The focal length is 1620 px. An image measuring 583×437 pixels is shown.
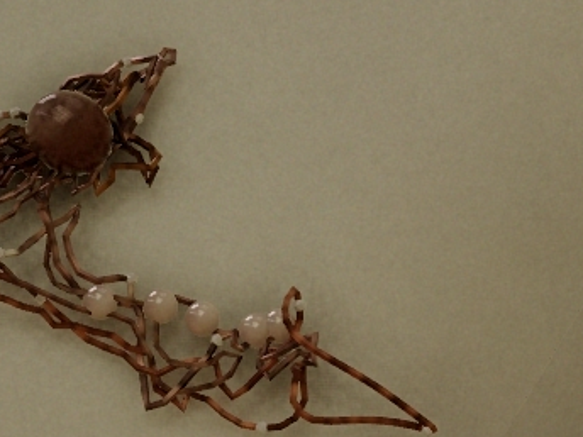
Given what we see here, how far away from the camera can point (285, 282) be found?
0.747 feet

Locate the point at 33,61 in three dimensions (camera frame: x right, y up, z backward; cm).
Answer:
(-3.8, 2.3, -23.6)

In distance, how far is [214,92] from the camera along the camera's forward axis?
0.236m

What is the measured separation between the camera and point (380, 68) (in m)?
0.239

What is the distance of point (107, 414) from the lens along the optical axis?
0.220 meters

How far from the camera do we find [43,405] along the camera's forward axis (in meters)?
0.220

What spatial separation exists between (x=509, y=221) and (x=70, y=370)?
0.216 ft

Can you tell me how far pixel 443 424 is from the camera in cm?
22.3

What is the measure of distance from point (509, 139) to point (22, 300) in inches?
2.90

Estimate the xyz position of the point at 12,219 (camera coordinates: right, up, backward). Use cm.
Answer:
(-4.0, 0.0, -22.8)

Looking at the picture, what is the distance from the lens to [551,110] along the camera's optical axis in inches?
9.39

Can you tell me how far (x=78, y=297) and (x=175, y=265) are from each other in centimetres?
1.5

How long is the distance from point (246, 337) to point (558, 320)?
0.145 feet

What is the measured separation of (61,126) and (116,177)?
14 millimetres

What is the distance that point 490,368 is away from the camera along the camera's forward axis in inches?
8.88

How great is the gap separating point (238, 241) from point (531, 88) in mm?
49

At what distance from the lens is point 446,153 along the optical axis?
0.772 feet

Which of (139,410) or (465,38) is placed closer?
(139,410)

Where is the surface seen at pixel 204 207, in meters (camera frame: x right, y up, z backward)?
(-0.012, 0.002, -0.230)
